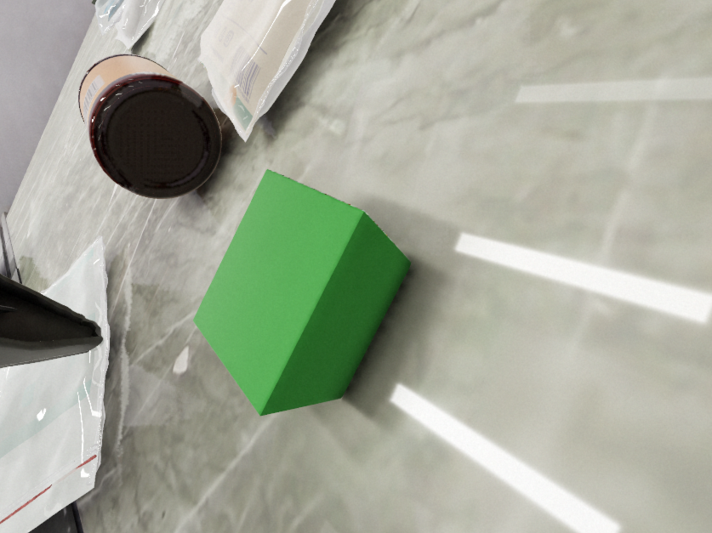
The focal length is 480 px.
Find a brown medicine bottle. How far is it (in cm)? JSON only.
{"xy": [164, 161], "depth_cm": 17.4}
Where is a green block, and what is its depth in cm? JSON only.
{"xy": [270, 319], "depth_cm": 8.9}
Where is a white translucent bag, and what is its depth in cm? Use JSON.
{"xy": [27, 450], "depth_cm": 19.2}
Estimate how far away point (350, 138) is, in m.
0.127
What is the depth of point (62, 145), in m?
0.495
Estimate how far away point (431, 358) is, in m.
0.087
